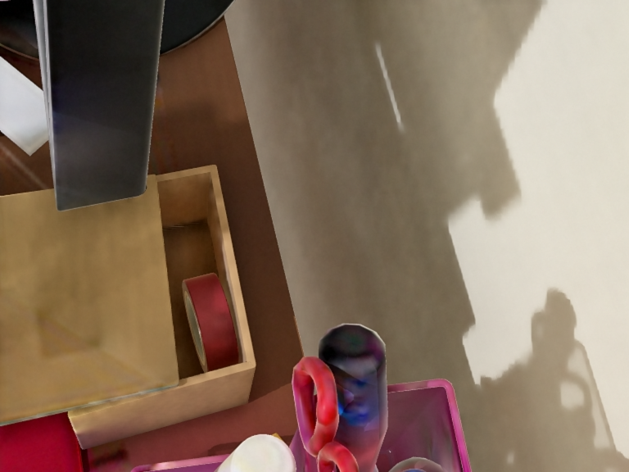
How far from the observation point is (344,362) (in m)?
0.286

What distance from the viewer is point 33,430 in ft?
1.280

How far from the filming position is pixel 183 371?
406 mm

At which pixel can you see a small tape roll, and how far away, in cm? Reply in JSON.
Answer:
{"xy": [222, 344], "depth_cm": 37.6}

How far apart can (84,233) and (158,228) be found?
0.027m

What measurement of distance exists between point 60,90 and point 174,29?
0.196m

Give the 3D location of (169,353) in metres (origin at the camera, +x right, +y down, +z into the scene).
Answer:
(-0.051, 0.041, 0.357)

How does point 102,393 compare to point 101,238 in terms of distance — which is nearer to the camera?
point 102,393

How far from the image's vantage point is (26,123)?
1.380ft

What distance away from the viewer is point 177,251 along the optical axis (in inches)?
16.80

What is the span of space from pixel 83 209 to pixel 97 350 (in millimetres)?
55

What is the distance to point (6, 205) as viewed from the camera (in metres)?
0.373

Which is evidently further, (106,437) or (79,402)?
(106,437)

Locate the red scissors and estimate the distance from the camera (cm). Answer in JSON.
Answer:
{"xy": [322, 428], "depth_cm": 28.1}

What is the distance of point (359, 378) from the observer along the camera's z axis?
0.937ft

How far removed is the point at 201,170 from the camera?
0.392 m

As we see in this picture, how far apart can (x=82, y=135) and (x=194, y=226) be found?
0.134 m

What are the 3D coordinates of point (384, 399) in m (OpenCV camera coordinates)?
(0.021, 0.048, 0.299)
